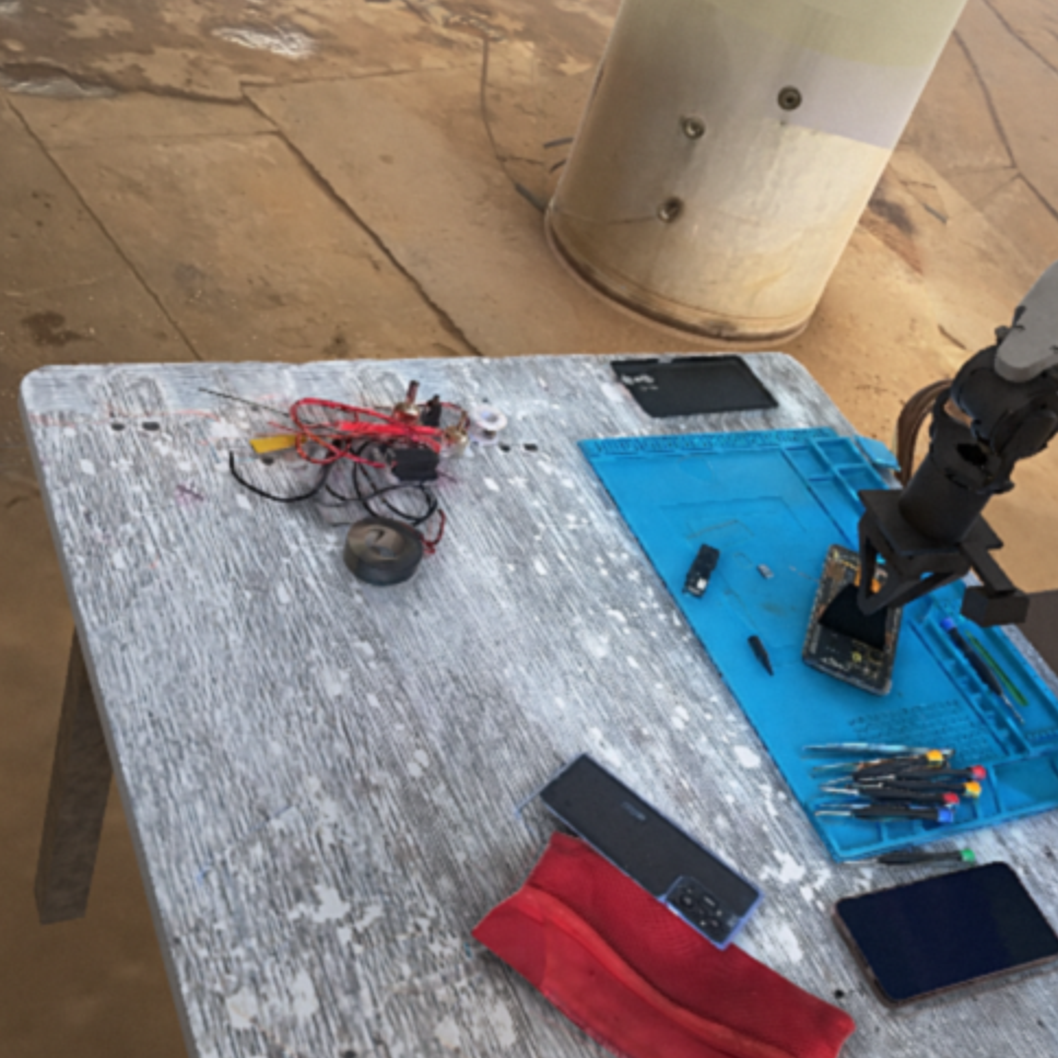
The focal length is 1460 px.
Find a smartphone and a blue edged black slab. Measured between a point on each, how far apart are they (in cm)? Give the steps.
Smartphone: at (962, 934), depth ≈ 102.9 cm
Blue edged black slab: at (669, 868), depth ≈ 99.6 cm
Offset across the image ≈ 21.6 cm
Depth offset = 102.9 − 99.6 = 3.3 cm
Distance = √(offset across the image² + depth offset²) = √(21.6² + 3.3²) = 21.9 cm
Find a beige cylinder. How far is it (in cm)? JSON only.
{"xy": [726, 73], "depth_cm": 257.5}
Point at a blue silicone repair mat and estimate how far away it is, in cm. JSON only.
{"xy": [744, 473], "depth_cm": 138.8}
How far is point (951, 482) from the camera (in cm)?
106.5
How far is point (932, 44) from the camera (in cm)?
262.0
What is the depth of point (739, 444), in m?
1.419
